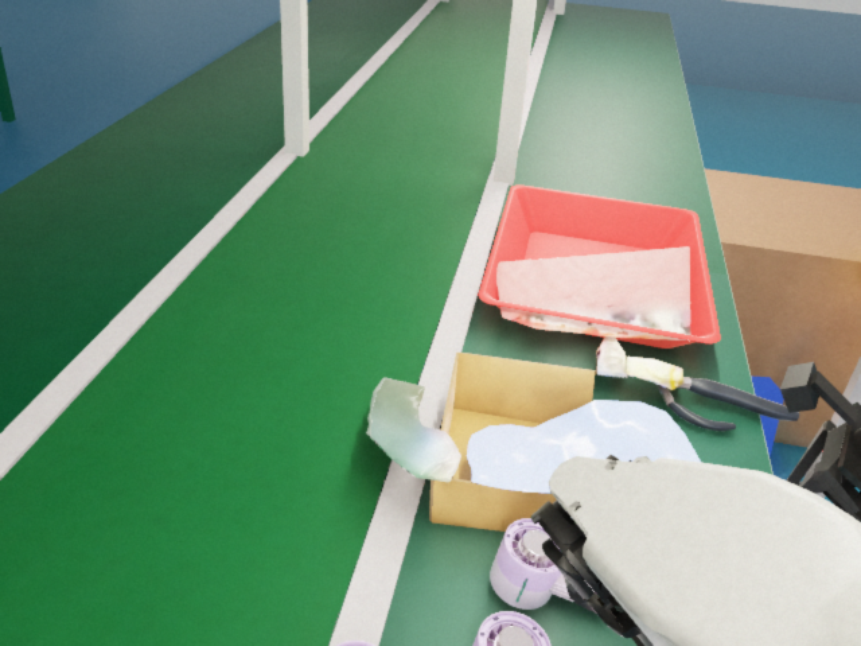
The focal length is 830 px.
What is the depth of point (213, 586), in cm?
79.1
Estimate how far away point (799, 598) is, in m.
0.320
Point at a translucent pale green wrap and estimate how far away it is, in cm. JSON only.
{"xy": [405, 438], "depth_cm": 87.4}
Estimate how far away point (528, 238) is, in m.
1.457
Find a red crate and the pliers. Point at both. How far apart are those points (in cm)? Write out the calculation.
Red crate: at (612, 249), depth ~ 144.8 cm
Pliers: at (715, 386), depth ~ 107.1 cm
Offset in the image plane ~ 21.7 cm
Depth offset = 144.8 - 107.1 = 37.7 cm
Straight-line distance = sqrt(offset in the image plane**2 + depth offset**2) = sqrt(21.7**2 + 37.7**2) = 43.5 cm
